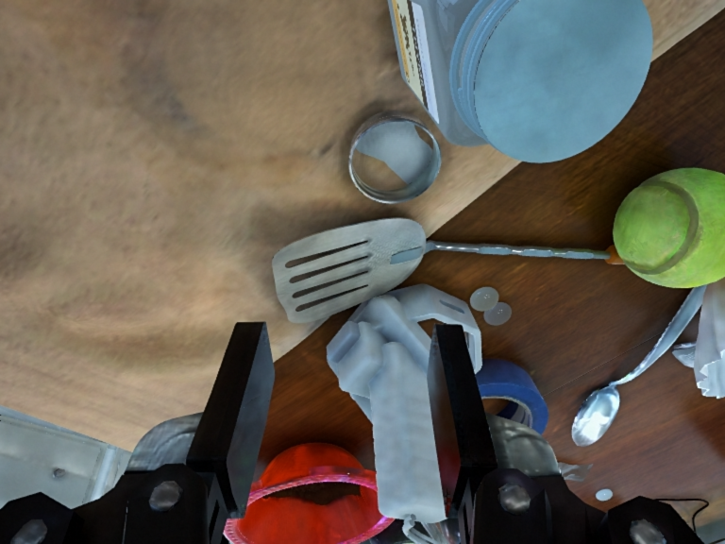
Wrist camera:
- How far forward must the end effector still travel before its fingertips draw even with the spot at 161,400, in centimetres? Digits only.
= 11.2
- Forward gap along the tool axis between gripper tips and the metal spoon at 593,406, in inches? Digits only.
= 6.3
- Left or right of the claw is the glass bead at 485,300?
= right
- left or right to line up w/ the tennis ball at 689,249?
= right
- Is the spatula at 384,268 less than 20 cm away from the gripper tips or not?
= Yep
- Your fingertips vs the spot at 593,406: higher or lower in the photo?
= Higher
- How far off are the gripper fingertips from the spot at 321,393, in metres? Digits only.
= 0.234
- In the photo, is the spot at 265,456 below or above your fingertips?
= Below
